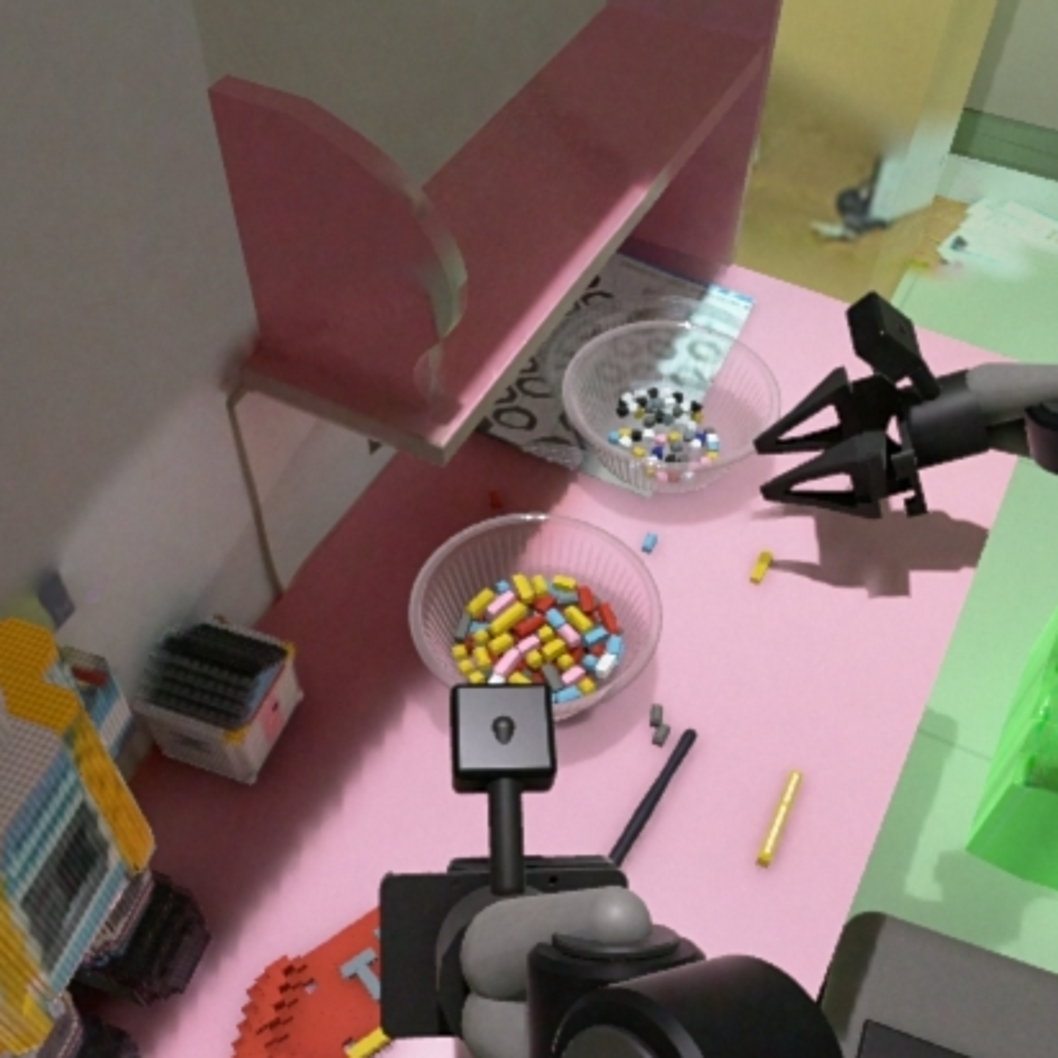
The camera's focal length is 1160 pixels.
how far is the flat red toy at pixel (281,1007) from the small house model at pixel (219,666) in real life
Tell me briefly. 20.3 cm or so.
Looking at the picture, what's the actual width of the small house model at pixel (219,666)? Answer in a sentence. I'd estimate 10.1 cm.
